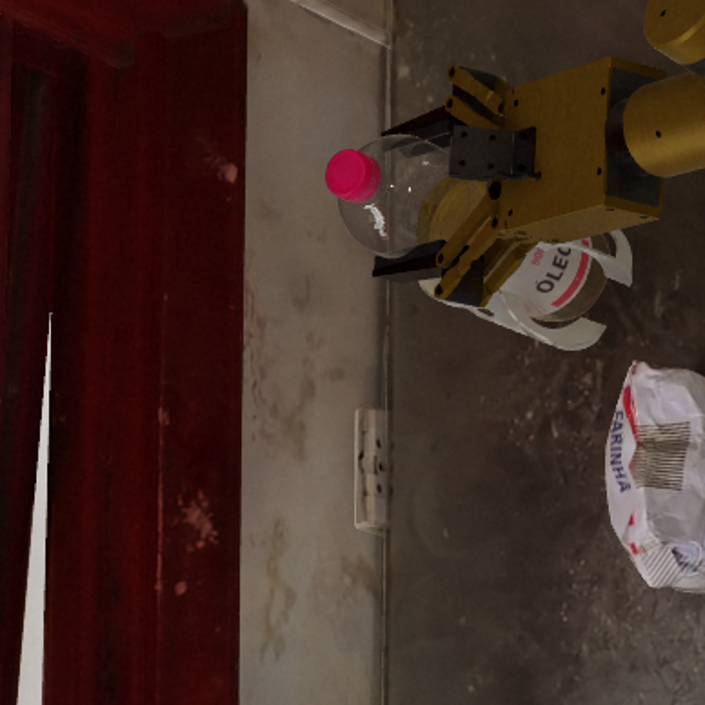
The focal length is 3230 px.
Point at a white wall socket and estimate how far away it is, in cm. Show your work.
Position in the image: (375, 478)
Opposite edges: (369, 405), (369, 532)
Span in pixels = 532 − 405 = 127 px
Actual span ≈ 8.3 cm
Distance = focal length × actual span ÷ span in pixels = 3230 × 8.3 ÷ 127 = 211.1 cm
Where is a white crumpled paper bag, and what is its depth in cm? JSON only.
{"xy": [680, 491], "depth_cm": 188.4}
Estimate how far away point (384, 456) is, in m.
2.12
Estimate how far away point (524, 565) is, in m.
2.05
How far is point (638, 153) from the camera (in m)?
1.68
